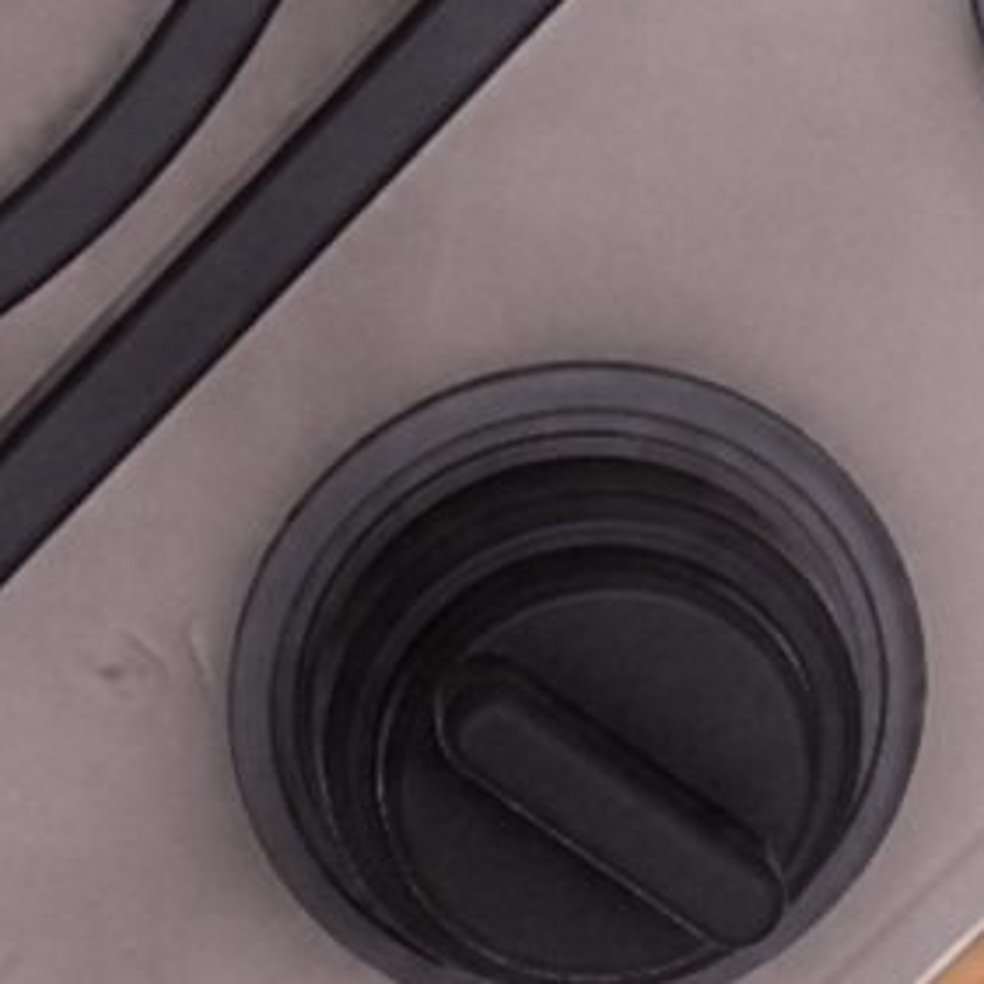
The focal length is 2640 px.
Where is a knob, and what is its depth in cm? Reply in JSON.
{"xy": [477, 614], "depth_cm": 18.0}
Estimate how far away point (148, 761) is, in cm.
19.7
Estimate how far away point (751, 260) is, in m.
0.19
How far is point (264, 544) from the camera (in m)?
0.19
